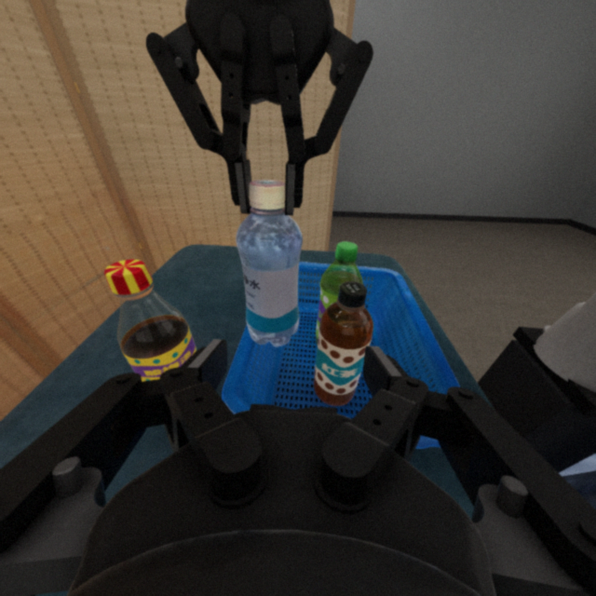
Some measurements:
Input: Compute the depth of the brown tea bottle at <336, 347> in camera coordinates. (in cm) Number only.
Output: 27.0
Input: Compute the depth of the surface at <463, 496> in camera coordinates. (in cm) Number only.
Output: 27.1
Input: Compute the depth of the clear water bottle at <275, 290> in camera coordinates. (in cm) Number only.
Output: 21.7
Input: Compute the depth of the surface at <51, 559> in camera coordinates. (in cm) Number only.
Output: 4.6
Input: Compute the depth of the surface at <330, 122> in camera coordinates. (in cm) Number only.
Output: 15.5
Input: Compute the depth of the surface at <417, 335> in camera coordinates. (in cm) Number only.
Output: 34.6
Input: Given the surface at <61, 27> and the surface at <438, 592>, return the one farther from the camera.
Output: surface at <61, 27>
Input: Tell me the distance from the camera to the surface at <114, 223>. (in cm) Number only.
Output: 97.4
